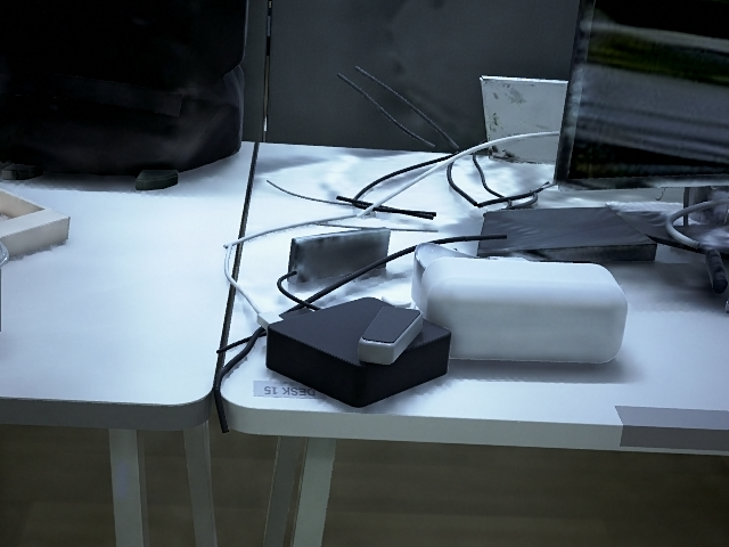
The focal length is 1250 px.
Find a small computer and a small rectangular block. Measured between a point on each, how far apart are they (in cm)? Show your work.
Small computer: at (313, 344), depth ≈ 105.5 cm
Small rectangular block: at (398, 321), depth ≈ 106.1 cm
Offset across the image ≈ 7.4 cm
Depth offset = 106.1 - 105.5 = 0.6 cm
Straight-line distance = √(offset across the image² + depth offset²) = √(7.4² + 0.6²) = 7.4 cm
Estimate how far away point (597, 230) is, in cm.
143.8
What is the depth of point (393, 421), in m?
1.037
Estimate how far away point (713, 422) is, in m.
1.061
